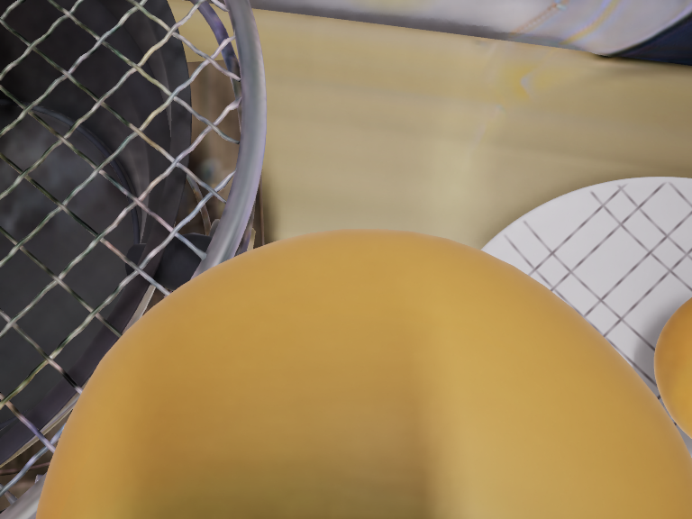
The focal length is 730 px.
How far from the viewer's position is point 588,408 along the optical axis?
67mm

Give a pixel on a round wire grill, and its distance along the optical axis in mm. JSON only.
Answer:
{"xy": [242, 18], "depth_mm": 202}

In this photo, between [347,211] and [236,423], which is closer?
[236,423]

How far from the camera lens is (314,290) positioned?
7.0 cm

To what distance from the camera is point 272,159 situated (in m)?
0.376

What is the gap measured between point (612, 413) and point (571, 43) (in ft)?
1.210

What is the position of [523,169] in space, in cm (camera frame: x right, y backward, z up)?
(9.1, -37.3, 4.6)

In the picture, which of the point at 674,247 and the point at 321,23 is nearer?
the point at 674,247

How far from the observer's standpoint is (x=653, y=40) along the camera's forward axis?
0.382 metres

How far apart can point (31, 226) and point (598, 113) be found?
282 millimetres

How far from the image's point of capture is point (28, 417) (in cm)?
18.1

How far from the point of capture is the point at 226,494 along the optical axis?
0.199 feet

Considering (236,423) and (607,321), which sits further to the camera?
(607,321)

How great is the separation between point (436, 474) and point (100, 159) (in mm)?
284

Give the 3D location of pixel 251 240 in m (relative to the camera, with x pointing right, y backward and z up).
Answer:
(-0.040, -0.312, 0.008)

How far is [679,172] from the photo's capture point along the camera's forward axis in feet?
1.218

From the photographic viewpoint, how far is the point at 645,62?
39.1 cm

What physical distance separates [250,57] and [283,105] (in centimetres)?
19.1
